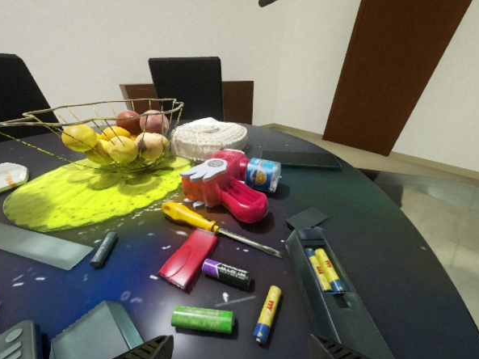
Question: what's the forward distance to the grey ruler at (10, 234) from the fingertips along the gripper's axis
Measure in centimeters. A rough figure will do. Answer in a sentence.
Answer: Along the gripper's pointing direction, the grey ruler at (10, 234) lies ahead of the fingertips by 14 cm.

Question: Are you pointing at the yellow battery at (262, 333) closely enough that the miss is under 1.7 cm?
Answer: nope

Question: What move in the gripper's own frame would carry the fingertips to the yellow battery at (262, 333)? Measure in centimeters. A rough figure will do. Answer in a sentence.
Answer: In the end effector's own frame, reaching the yellow battery at (262, 333) takes a move of 2 cm to the right, 3 cm down and 4 cm forward.

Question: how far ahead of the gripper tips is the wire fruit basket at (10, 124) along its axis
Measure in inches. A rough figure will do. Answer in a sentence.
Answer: The approach depth from the fingertips to the wire fruit basket at (10, 124) is about 5 in.

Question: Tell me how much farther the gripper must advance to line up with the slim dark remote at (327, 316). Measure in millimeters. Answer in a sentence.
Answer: In the pointing direction, the distance still to close between the jaws and the slim dark remote at (327, 316) is 42 mm.

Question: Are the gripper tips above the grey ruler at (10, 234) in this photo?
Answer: Nope.

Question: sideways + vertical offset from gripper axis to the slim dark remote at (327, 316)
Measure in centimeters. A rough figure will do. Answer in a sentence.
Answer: To center the slim dark remote at (327, 316) on the tool axis, the gripper moves 7 cm to the right and 2 cm down.

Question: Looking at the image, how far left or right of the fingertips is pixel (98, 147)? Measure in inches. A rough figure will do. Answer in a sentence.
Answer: The horizontal offset in the image from the tool tip to pixel (98, 147) is 10 in to the left.

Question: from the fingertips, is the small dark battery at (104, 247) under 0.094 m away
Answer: nope

